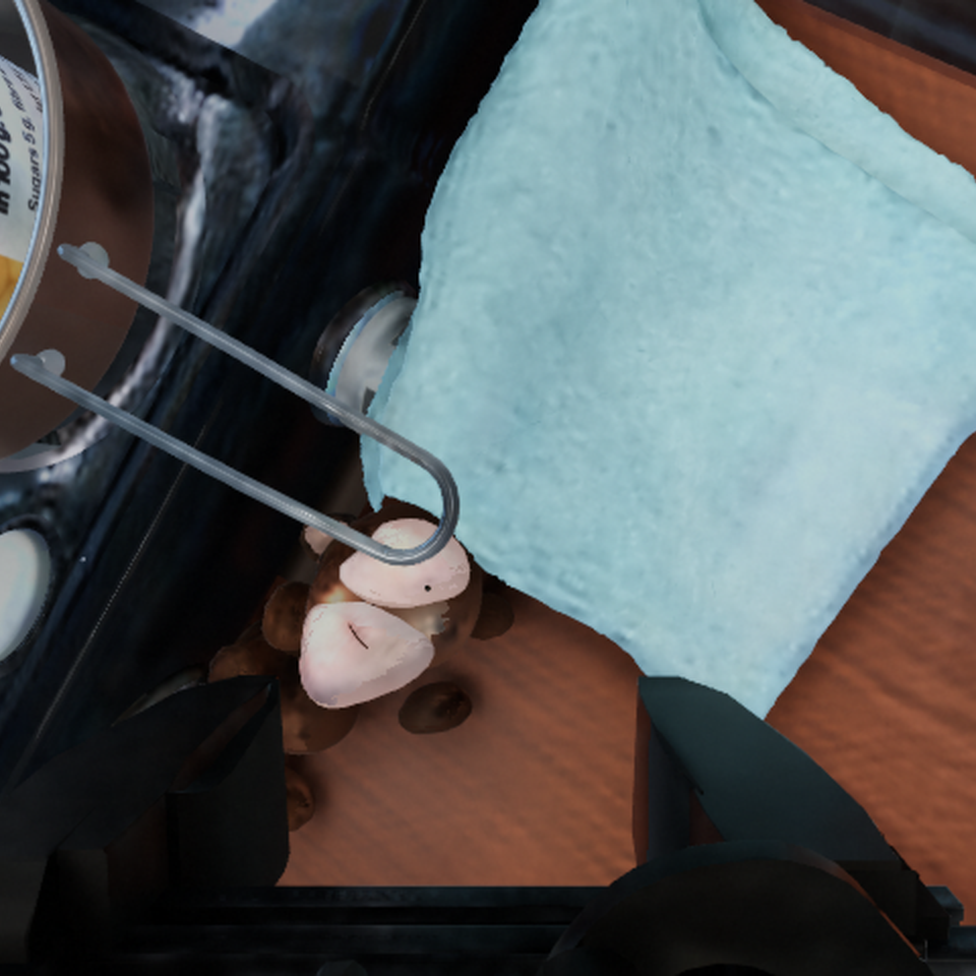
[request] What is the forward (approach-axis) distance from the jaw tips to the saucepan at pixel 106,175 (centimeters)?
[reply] roughly 2.2 cm
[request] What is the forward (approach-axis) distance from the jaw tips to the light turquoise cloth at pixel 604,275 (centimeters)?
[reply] roughly 4.2 cm
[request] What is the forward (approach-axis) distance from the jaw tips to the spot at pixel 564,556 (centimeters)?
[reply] roughly 4.0 cm
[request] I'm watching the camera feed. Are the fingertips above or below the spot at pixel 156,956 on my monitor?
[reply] above
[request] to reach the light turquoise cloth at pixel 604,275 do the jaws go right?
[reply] yes
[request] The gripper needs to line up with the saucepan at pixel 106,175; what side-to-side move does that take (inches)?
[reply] left by 2.2 in
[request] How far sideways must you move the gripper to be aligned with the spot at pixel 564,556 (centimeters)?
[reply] right by 1.6 cm
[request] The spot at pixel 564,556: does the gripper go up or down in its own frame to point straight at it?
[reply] up
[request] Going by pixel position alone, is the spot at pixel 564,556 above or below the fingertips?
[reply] above
